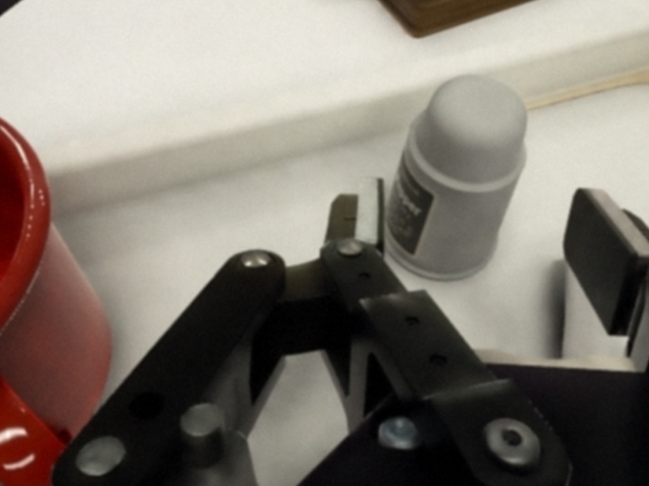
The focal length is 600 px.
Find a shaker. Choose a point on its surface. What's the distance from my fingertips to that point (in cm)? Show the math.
Where the fingertips would meet: at (471, 210), depth ≈ 16.9 cm
Shaker: at (478, 140), depth ≈ 16.8 cm
Ahead = object depth - fingertip depth = 16.8 - 16.9 = -0.1 cm
Right of the fingertips ≈ 0.2 cm
Down from the fingertips ≈ -2.0 cm
Distance = √(ahead² + right² + down²) = √((-0.1)² + 0.2² + (-2.0)²) = 2.0 cm
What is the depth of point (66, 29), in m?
0.289
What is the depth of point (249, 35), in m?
0.296
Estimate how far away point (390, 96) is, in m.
0.239
